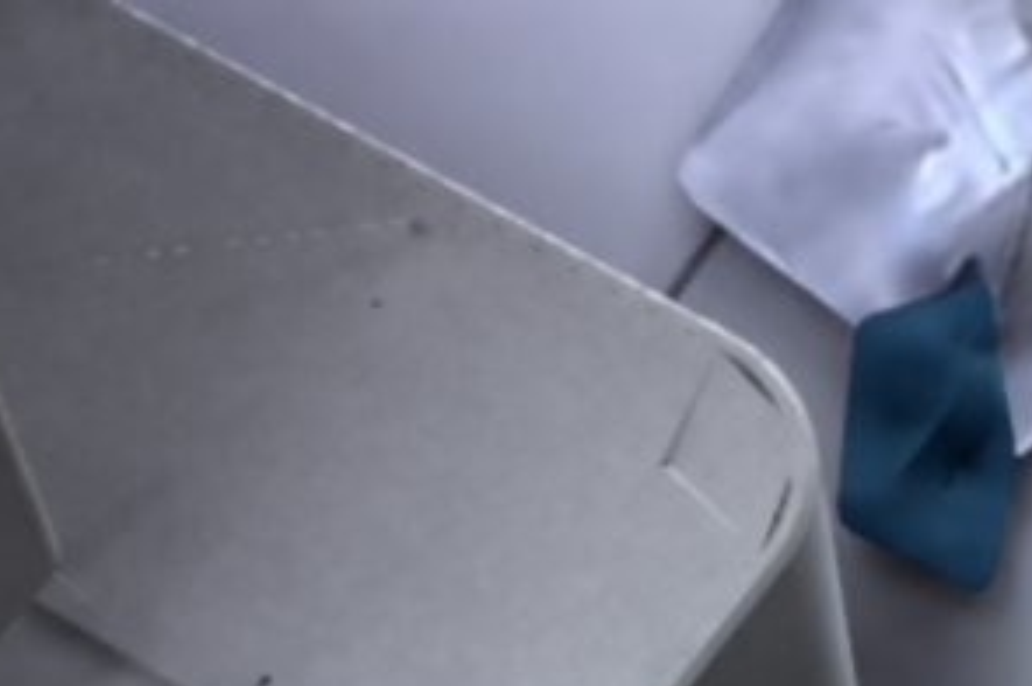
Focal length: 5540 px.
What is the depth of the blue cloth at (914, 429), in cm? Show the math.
True span ≈ 5.1 cm
Opposite edges: (843, 422), (1014, 439)
Span in the image = √((1014 − 843)² + (439 − 422)²) = 172 px
Depth = focal length × true span / span in the image = 5540 × 5.1 / 172 = 164.3 cm
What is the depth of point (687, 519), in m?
1.373
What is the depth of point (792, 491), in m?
1.376
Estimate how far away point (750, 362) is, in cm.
139.3
